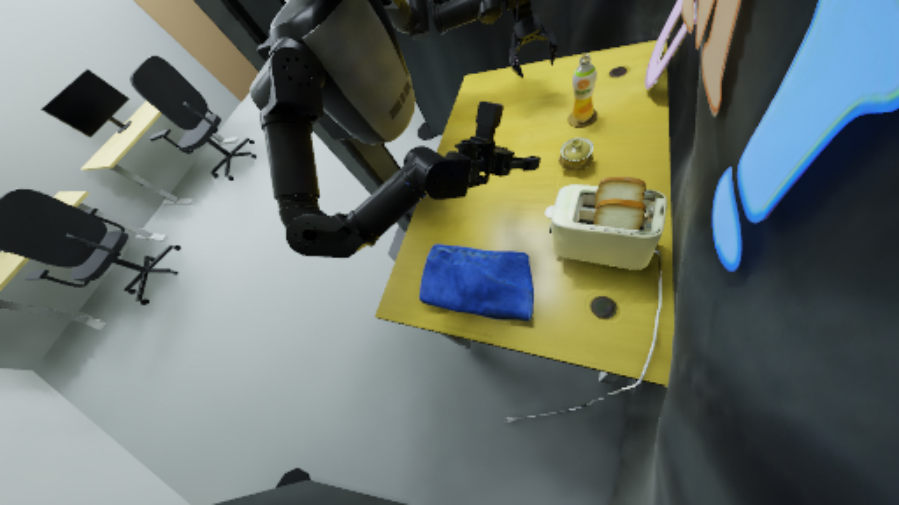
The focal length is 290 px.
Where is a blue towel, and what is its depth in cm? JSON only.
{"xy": [496, 283], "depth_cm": 77.0}
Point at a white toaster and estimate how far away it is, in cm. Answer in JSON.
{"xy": [578, 202], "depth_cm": 68.6}
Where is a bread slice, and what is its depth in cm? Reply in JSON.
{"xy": [618, 207], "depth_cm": 59.0}
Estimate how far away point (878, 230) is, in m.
0.177
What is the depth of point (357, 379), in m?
1.651
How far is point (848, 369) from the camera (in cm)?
17.2
